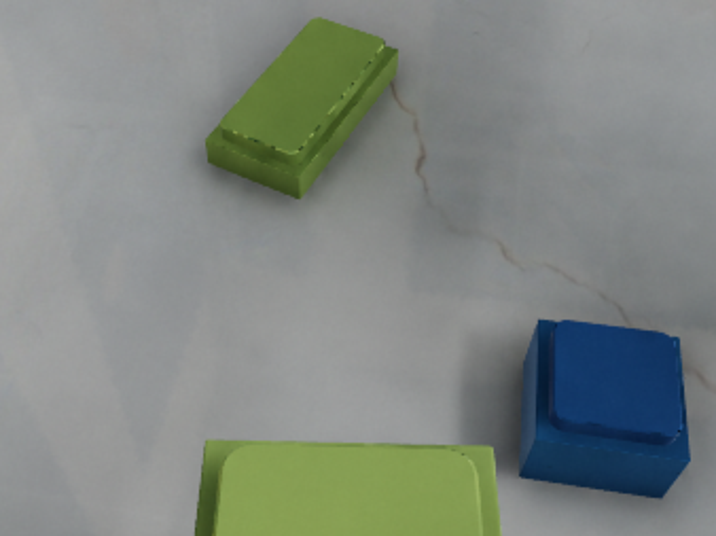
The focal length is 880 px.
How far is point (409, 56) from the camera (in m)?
0.291
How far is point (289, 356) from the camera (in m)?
0.223
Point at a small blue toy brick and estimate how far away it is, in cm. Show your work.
Pixel: (573, 435)
Opposite edges: (521, 397), (686, 418)
Apparent size = √((686 - 521)² + (418 - 397)²) = 166 px
Actual size ≈ 3.7 cm
Depth = focal length · actual size / apparent size = 880 · 3.7 / 166 = 19.6 cm
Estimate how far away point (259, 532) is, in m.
0.086
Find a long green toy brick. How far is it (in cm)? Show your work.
Pixel: (278, 134)
Opposite edges: (261, 74), (347, 139)
Apparent size = √((347 - 261)² + (139 - 74)²) = 108 px
Actual size ≈ 3.2 cm
Depth = focal length · actual size / apparent size = 880 · 3.2 / 108 = 26.1 cm
